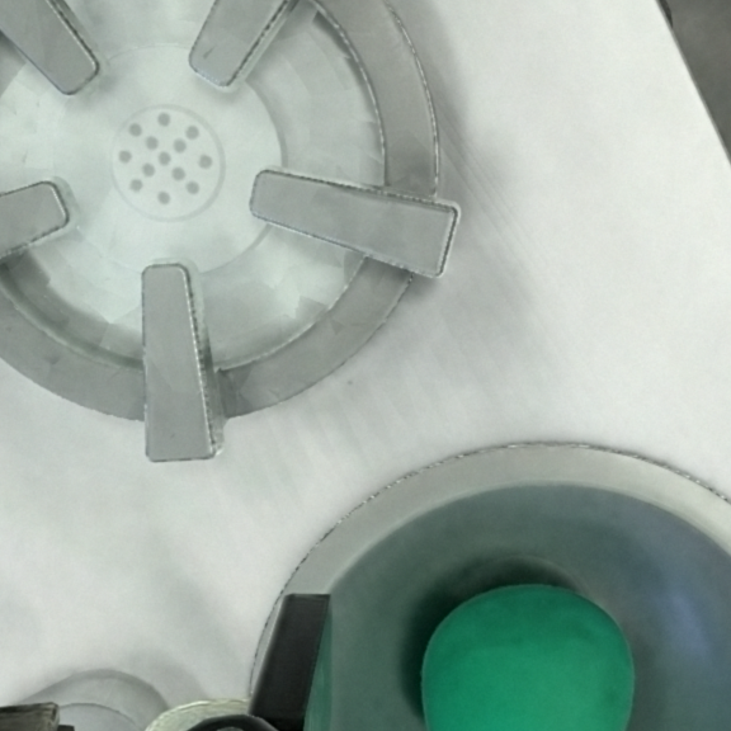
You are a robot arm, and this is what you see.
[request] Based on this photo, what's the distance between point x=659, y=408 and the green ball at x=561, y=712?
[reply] 94 mm
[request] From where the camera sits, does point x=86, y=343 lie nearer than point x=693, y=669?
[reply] Yes
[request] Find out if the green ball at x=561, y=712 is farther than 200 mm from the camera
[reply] Yes
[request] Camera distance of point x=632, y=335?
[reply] 259 mm
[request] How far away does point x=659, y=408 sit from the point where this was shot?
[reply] 263 mm
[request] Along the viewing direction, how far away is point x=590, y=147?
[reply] 250 mm
